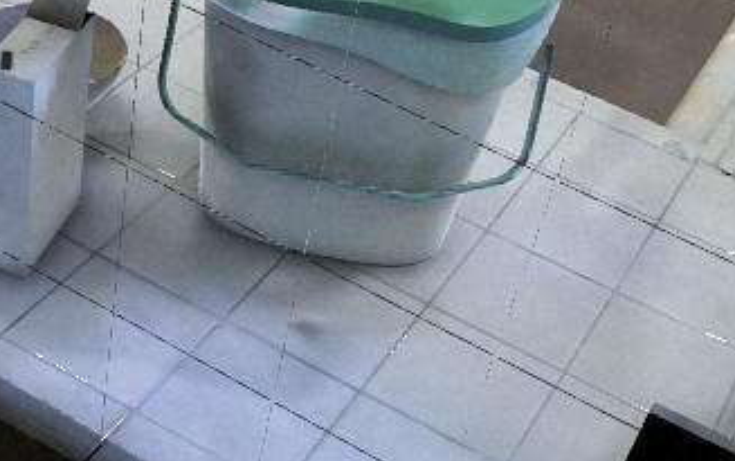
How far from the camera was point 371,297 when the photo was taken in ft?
3.44

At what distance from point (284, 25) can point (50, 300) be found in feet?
0.85

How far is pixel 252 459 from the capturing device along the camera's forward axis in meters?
0.91

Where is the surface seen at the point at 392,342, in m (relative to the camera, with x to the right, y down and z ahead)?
(0.018, 0.082, 1.017)

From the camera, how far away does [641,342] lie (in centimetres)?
107.0

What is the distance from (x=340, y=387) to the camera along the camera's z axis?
0.97 metres

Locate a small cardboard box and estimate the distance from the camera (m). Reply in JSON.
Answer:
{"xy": [19, 214], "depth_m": 0.961}

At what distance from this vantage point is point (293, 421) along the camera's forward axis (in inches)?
36.99

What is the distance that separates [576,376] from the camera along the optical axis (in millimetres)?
1028

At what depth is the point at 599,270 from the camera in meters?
1.13

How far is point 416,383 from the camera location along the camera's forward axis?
990 mm

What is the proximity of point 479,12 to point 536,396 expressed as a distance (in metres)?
0.28

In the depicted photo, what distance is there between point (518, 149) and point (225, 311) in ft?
1.15

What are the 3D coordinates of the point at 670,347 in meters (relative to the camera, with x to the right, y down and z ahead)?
(0.230, 0.089, 1.072)

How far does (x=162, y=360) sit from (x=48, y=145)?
168 millimetres
